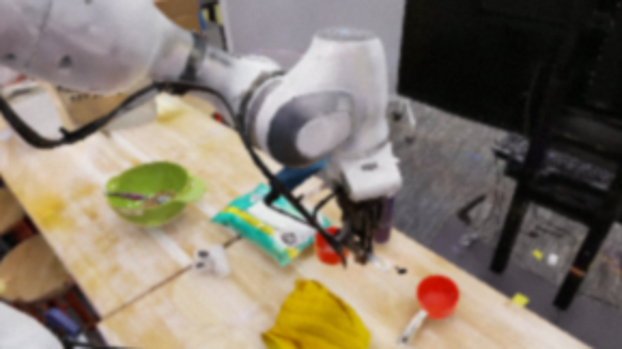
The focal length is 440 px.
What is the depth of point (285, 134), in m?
0.458
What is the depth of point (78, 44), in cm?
31.5
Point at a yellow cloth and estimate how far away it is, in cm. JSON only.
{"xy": [323, 324], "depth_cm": 70.9}
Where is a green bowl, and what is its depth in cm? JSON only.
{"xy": [171, 179], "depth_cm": 108.8}
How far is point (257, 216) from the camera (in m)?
0.955
